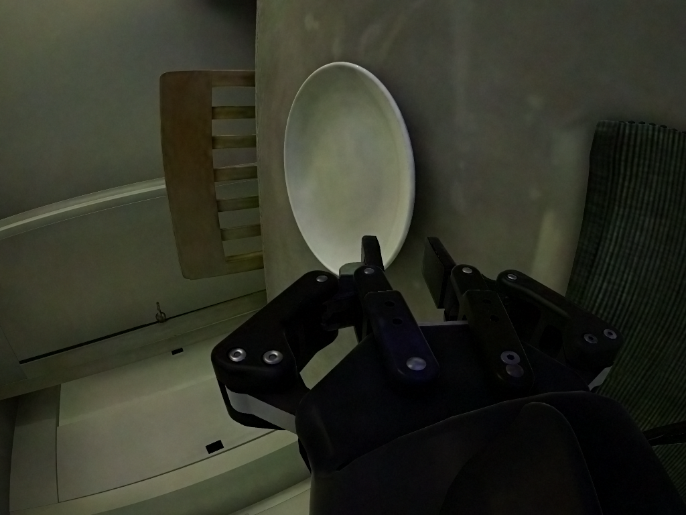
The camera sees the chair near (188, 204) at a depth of 0.597 metres.
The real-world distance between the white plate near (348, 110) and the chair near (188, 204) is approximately 0.449 metres.
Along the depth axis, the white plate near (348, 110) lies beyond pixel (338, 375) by 0.188 metres.
